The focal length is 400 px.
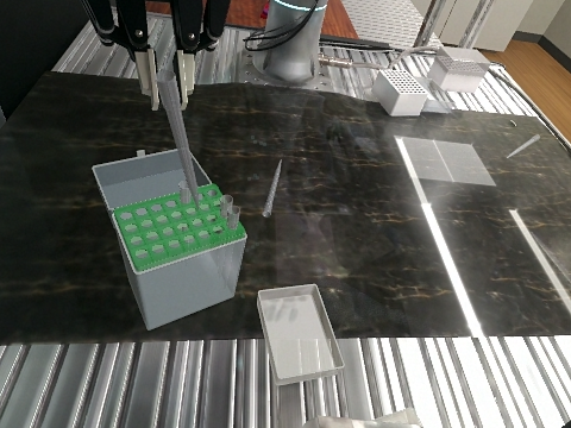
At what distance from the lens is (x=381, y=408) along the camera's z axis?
1.520 ft

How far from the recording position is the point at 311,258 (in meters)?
0.597

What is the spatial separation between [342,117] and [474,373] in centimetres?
57.0

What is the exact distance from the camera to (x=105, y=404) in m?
0.416

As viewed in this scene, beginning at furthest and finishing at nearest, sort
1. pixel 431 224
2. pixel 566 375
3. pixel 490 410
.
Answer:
1. pixel 431 224
2. pixel 566 375
3. pixel 490 410

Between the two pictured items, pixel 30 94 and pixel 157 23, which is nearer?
pixel 30 94

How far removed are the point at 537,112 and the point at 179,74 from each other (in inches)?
42.86

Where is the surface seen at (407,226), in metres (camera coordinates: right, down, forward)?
(0.207, 0.021, 0.681)

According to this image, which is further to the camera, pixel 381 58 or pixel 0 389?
pixel 381 58

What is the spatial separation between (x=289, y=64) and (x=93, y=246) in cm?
58.1

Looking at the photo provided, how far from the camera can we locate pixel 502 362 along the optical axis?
53.4cm

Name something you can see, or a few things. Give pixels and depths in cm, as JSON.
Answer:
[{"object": "pipette tip holder", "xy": [133, 215], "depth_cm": 41.9}, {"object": "white pipette tip box", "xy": [399, 101], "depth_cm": 90.1}, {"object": "translucent lid", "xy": [312, 346], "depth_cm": 49.8}]

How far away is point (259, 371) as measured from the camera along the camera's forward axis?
46.7 centimetres

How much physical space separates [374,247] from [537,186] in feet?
1.445

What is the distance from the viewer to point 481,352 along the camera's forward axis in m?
0.543

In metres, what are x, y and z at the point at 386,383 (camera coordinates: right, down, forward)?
(0.122, 0.206, 0.485)

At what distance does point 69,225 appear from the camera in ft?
1.842

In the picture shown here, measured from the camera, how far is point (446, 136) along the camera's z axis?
0.909 meters
